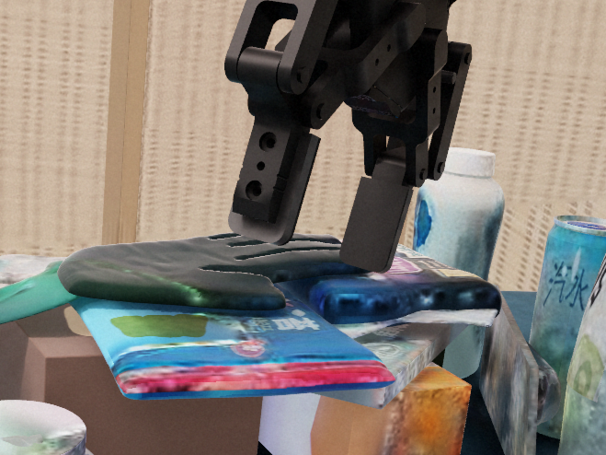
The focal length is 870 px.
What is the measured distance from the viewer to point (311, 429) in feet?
1.58

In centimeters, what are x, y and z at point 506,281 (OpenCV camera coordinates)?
(37.5, 10.0, 162.8)

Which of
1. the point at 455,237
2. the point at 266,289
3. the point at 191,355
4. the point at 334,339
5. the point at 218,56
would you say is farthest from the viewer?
the point at 218,56

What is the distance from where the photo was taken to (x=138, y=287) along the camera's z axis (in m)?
0.45

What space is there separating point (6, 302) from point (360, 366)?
0.653ft

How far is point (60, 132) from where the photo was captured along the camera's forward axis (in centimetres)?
153.9

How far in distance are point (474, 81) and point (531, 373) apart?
1.13 metres

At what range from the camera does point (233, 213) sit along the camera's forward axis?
292 mm

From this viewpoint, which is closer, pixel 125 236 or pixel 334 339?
pixel 334 339

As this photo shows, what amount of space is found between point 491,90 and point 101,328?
1.24 meters

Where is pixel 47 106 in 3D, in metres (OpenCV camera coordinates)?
(-0.447, -0.211, 1.528)

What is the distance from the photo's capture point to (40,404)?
0.41 metres

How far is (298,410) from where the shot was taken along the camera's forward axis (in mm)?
495

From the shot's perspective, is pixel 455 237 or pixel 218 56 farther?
pixel 218 56

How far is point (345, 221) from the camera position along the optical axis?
160.2cm

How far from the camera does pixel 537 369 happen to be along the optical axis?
1.599 ft

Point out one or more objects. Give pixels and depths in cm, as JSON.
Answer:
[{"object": "black glove", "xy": [193, 261], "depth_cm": 51.2}]

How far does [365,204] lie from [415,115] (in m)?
0.04
